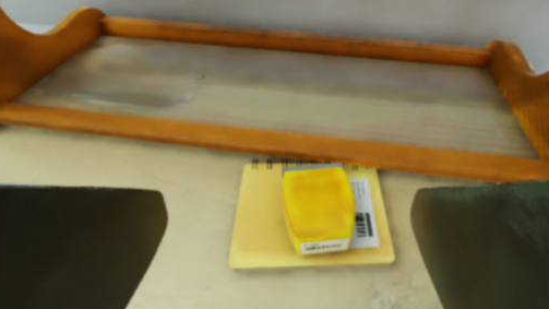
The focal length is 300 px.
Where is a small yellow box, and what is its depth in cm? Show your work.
Location: (306, 211)
Edge pixels: (315, 164), (323, 252)
Size in pixels = √((323 - 315)² + (252 - 164)²) = 88 px
Actual size ≈ 5.6 cm
Depth = focal length · actual size / size in pixels = 300 · 5.6 / 88 = 19.1 cm
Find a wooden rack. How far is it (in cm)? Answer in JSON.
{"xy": [91, 78], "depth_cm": 30.3}
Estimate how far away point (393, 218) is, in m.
0.211
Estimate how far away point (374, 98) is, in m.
0.285
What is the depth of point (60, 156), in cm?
24.8
